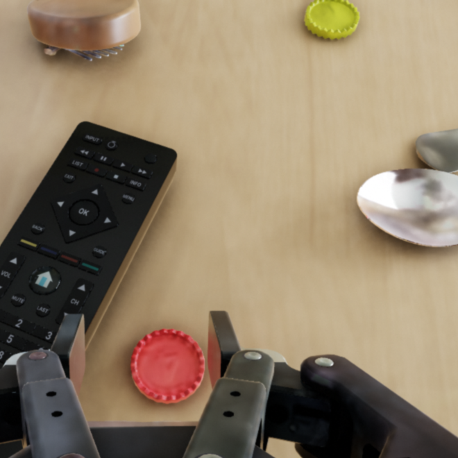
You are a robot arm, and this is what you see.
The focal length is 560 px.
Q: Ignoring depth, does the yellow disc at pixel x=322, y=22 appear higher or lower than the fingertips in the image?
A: In the image, the yellow disc at pixel x=322, y=22 appears higher than the fingertips.
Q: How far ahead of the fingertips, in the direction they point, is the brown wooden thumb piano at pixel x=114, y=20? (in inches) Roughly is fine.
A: 6 in in the pointing direction.
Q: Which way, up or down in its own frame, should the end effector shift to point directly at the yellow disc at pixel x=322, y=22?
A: For pointing at the yellow disc at pixel x=322, y=22, the required vertical shift in the gripper frame is up.
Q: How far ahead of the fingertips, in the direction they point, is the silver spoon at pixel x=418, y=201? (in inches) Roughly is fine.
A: 4 in in the pointing direction.
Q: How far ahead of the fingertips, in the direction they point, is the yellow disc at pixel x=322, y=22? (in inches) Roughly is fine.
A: 7 in in the pointing direction.
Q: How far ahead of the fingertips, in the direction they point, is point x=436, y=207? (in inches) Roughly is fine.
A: 3 in in the pointing direction.
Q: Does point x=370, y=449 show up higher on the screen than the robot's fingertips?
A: No.
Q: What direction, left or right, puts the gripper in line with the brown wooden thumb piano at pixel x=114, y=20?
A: I'd say left.
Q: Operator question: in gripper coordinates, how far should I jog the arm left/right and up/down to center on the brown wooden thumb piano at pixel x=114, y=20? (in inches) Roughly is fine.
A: Go 1 in to the left and 5 in up.
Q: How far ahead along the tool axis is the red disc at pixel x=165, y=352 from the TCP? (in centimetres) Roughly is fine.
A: Something like 4 cm.
